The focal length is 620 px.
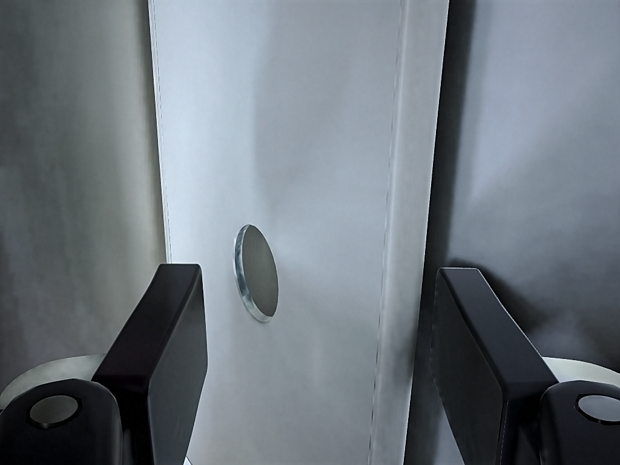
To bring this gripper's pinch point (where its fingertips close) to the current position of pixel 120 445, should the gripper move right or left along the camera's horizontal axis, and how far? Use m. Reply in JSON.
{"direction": "left", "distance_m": 0.021}

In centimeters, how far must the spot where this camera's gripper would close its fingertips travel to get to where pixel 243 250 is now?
4.8

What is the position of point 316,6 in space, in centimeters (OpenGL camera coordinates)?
(0.1, 3.4, -9.2)

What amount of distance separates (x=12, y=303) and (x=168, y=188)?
51mm

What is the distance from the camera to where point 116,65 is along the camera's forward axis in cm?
15.7

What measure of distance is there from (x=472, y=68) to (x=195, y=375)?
6.6 centimetres

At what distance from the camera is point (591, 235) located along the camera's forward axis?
8.7 centimetres

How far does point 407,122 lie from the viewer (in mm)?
82

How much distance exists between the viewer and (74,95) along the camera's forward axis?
0.154m

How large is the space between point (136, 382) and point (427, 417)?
7.3 cm

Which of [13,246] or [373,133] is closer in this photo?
[373,133]

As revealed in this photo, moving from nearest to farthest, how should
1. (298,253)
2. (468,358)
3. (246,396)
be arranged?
(468,358), (298,253), (246,396)

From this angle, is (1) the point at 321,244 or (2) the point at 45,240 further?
(2) the point at 45,240

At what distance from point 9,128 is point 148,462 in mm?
105

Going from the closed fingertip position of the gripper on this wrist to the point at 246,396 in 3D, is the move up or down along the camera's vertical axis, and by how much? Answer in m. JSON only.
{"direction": "down", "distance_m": 0.025}

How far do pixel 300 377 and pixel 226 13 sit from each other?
0.071m

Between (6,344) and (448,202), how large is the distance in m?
0.124

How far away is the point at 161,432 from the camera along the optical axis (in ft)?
0.254

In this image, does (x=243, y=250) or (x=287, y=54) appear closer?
(x=287, y=54)

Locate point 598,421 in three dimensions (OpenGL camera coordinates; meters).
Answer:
(0.028, -0.019, -0.060)

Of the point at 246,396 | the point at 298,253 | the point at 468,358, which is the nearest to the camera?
the point at 468,358

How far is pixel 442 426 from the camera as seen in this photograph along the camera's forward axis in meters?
0.122

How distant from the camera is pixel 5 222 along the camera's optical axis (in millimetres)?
154

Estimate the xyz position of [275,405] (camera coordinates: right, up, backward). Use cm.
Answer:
(-0.7, -3.7, -13.1)

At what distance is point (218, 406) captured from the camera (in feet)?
0.534

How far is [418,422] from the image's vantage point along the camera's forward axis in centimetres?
12.8

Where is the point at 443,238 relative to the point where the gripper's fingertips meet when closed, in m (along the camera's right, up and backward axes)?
(0.023, 0.013, -0.001)
